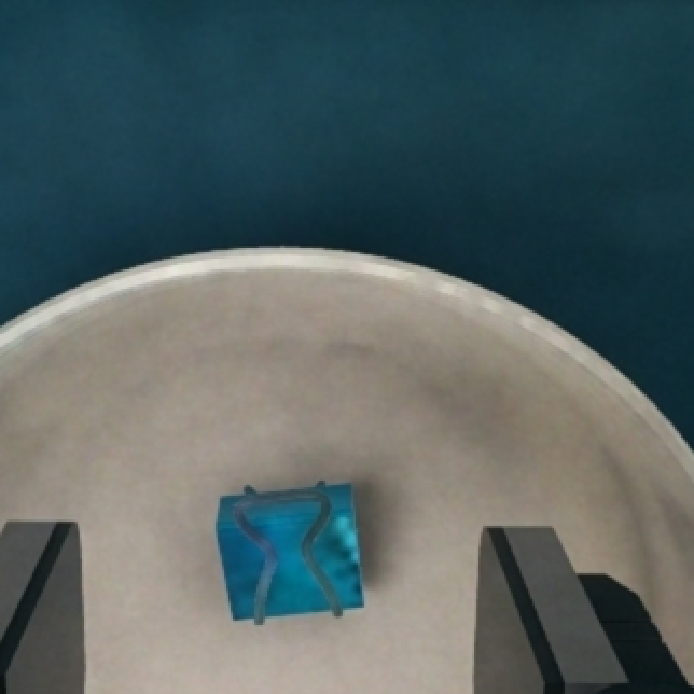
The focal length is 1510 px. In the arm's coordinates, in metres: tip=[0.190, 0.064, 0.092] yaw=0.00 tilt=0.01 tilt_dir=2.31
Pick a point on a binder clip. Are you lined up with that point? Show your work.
Binder clip: pixel (294, 574)
Where the gripper would land: (287, 414)
Gap right in the image ≈ 0.001 m
Gap up in the image ≈ -0.022 m
Image right, in the arm's axes = (cos(yaw), sin(yaw)) = (cos(0.00), sin(0.00)) = (1.000, 0.000)
Image up, in the arm's axes = (-sin(yaw), cos(yaw)) = (0.000, 1.000)
Move = gap right × image right + gap up × image up = 0.001 × (1.000, 0.000) + (-0.022) × (0.000, 1.000) = (0.001, -0.022) m
Target = tip + move = (0.190, 0.064) + (0.001, -0.022) = (0.191, 0.042) m
Distance to move = √(0.001² + (-0.022)²) = 0.022 m
Lined up (within 0.02 m)? 0.022 ≥ 0.02, so no
